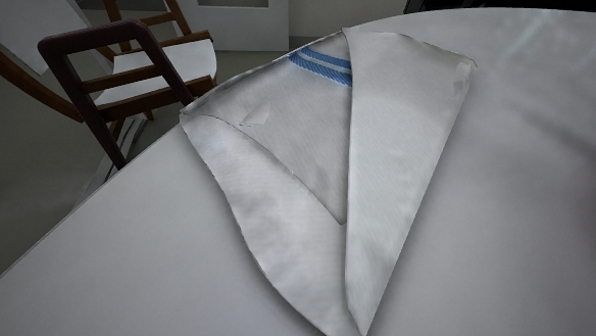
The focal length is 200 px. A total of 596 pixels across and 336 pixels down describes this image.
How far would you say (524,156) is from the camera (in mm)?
92

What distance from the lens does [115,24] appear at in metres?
0.470

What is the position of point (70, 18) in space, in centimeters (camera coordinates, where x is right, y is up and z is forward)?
(-82.6, 54.7, 71.1)

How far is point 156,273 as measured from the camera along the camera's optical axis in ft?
0.196

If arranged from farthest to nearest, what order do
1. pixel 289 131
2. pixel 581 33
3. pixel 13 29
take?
pixel 13 29 > pixel 581 33 > pixel 289 131

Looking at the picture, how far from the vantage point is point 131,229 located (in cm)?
6.7

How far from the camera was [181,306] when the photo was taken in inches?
2.17

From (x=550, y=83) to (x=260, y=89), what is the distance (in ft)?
0.674

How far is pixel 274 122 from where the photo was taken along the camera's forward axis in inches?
3.58

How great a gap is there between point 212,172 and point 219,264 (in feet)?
0.108

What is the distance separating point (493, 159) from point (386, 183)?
0.064m

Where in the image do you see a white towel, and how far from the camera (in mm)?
[299, 139], 84 mm

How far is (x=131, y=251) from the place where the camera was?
6.3 centimetres

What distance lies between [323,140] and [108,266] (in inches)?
3.25

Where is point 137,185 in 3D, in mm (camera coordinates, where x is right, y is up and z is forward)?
(-62, -6, 77)

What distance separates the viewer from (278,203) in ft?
0.228

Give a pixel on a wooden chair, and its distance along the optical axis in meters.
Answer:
(190,63), 0.827 meters

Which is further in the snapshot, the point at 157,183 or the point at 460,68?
the point at 460,68

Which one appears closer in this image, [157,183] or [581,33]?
[157,183]
